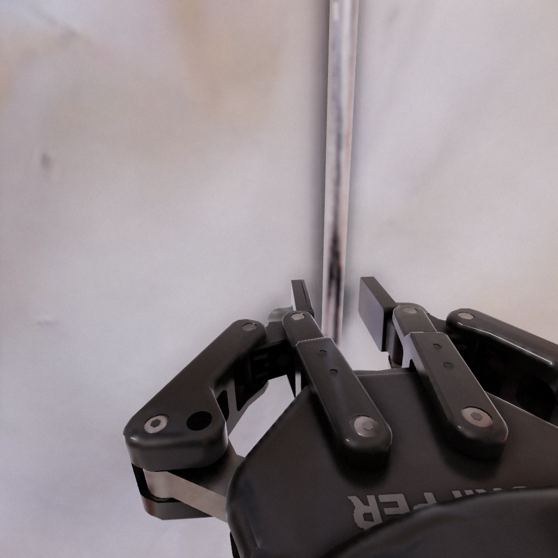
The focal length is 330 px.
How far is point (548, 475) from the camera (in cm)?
6.5
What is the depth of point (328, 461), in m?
0.069
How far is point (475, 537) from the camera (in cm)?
3.3
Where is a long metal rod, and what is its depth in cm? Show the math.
Pixel: (332, 247)
Edge pixels: (325, 174), (349, 175)
Size in the image = √((349 − 325)² + (175 − 174)²) = 24 px
Actual size ≈ 1.1 cm
Depth = focal length × actual size ÷ size in the image = 330 × 1.1 ÷ 24 = 15.1 cm
